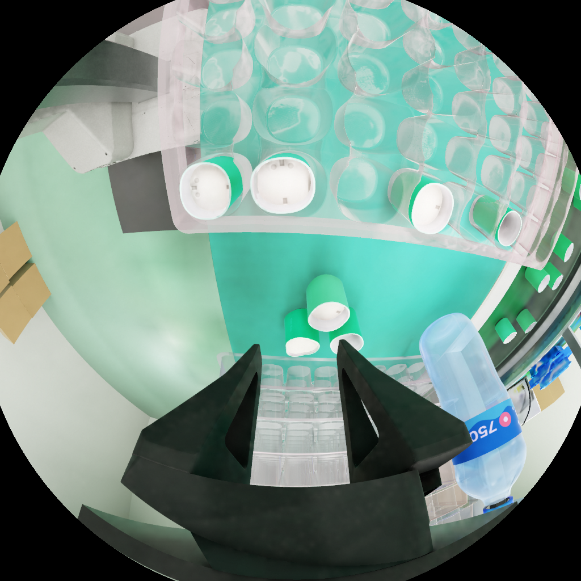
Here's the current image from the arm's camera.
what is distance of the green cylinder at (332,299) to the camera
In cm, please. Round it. Somewhere near 14 centimetres.
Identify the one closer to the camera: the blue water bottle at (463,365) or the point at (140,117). Should be the blue water bottle at (463,365).
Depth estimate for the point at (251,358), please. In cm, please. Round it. Its depth is about 9 centimetres.
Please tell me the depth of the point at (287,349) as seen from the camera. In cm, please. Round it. That's 18 centimetres.
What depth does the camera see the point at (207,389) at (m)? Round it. About 0.06 metres from the camera.
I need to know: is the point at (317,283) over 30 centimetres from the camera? Nope
